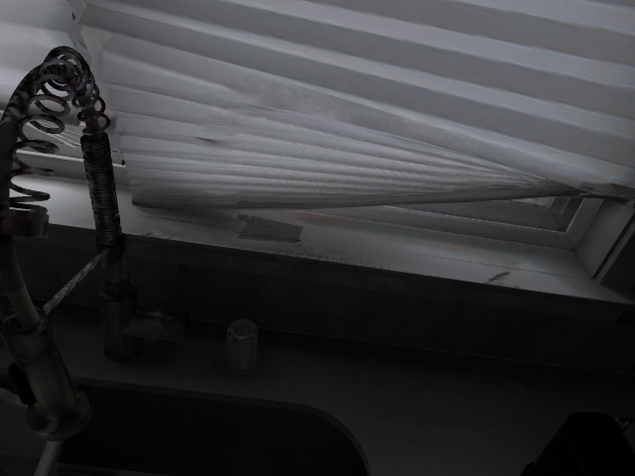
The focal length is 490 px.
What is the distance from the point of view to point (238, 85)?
564 millimetres

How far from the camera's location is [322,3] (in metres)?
0.493

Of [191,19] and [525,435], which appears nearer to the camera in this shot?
[191,19]

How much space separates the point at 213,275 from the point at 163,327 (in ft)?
0.336

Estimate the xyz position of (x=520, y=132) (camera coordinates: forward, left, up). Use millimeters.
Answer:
(571, -237, 123)

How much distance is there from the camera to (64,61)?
35.2cm

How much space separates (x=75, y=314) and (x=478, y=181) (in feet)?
1.994

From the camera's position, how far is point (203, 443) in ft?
2.399

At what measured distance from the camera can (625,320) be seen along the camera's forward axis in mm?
742

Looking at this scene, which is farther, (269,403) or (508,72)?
(269,403)

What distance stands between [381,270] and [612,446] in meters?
0.312

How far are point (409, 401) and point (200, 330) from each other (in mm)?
324

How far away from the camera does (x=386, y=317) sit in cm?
74.1

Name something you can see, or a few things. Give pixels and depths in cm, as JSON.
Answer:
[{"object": "faucet", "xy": [117, 332], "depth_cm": 64.3}, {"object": "flat grey rectangle", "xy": [267, 232], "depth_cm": 67.4}, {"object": "tap lever", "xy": [172, 319], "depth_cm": 65.0}]

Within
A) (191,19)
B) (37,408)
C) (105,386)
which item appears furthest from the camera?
(105,386)

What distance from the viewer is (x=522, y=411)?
0.708 m

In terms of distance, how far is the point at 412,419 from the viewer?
0.670m

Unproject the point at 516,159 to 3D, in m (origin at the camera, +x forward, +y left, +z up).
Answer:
(0.606, -0.247, 0.098)
